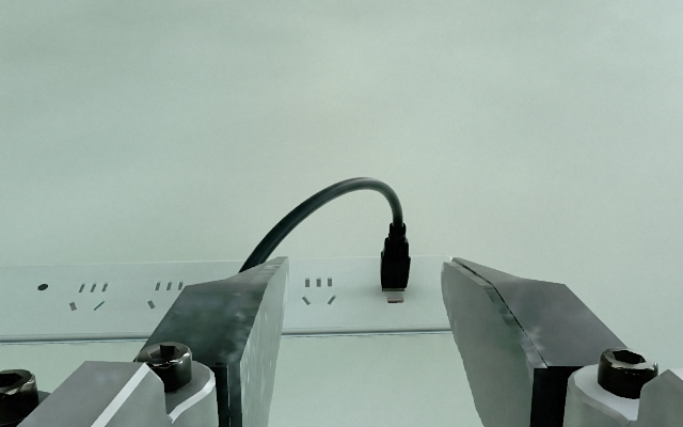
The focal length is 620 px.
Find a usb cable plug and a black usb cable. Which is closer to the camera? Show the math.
Usb cable plug: pixel (392, 273), depth ≈ 33.3 cm
Black usb cable: pixel (377, 184), depth ≈ 26.6 cm
Compare the depths: 26.6 < 33.3
Answer: black usb cable
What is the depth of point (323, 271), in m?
0.36
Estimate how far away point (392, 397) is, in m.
0.29
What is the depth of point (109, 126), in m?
0.50
